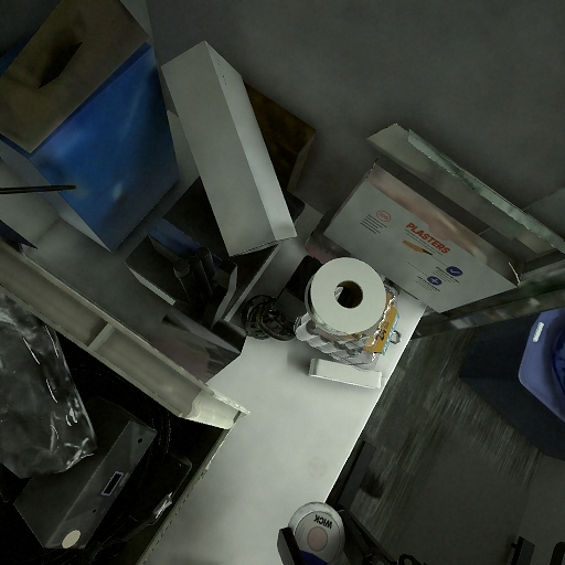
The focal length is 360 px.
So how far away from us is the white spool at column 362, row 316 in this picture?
0.271 m
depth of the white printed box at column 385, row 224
0.299 m
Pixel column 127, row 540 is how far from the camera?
0.230 m
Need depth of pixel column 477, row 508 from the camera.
1.697 m
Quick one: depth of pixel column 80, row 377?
0.277 m
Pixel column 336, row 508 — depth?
1.515 m
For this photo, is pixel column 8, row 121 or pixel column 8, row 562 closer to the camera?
Pixel column 8, row 121
